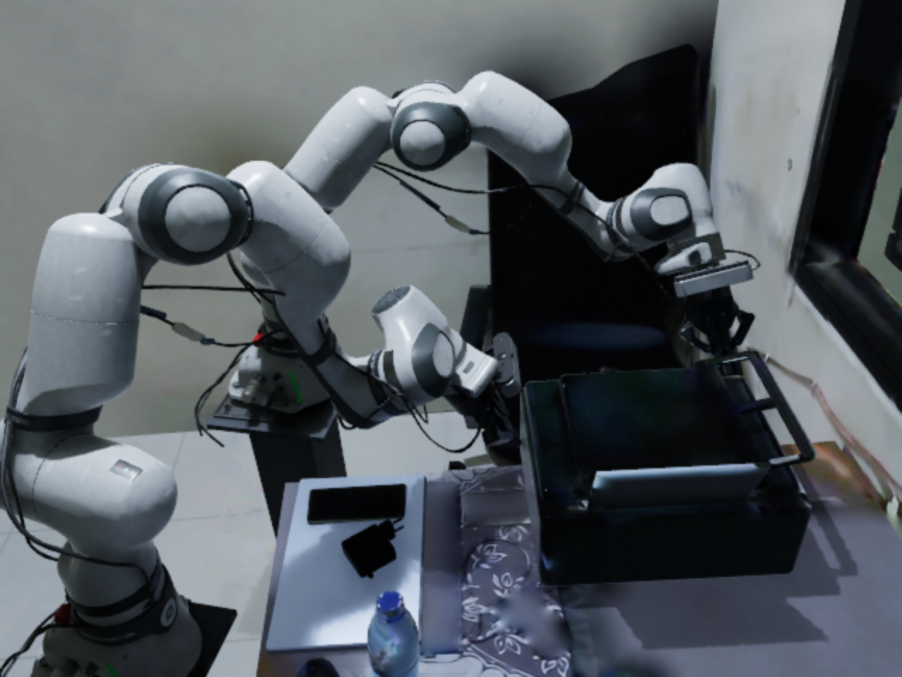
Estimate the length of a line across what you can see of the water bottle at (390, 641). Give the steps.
Physical size ≈ 6.1 cm
Edge pixels: (366, 641), (418, 641)
Size in pixels = 418 - 366 = 52 px
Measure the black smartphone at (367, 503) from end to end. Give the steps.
Physical size ≈ 16.0 cm
Edge pixels: (308, 507), (405, 501)
Size in pixels = sqrt((405 - 308)^2 + (507 - 501)^2) = 97 px
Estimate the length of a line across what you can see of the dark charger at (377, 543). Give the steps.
Physical size ≈ 6.5 cm
Edge pixels: (368, 527), (388, 563)
Size in pixels = sqrt((388 - 368)^2 + (563 - 527)^2) = 41 px
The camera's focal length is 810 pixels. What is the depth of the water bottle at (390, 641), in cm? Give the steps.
Distance = focal length * physical size / size in pixels = 810 * 6.1 / 52 = 95.0 cm
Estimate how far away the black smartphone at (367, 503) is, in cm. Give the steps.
Distance = focal length * physical size / size in pixels = 810 * 16.0 / 97 = 133.6 cm
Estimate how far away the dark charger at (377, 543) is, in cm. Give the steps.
Distance = focal length * physical size / size in pixels = 810 * 6.5 / 41 = 128.4 cm
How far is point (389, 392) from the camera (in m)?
1.116
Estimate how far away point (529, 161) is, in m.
1.270
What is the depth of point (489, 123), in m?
1.241
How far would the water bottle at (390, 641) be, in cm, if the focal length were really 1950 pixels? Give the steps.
Distance = focal length * physical size / size in pixels = 1950 * 6.1 / 52 = 228.8 cm
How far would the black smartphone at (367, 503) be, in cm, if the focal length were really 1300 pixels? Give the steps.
Distance = focal length * physical size / size in pixels = 1300 * 16.0 / 97 = 214.4 cm
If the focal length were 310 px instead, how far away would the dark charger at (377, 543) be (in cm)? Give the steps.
Distance = focal length * physical size / size in pixels = 310 * 6.5 / 41 = 49.1 cm
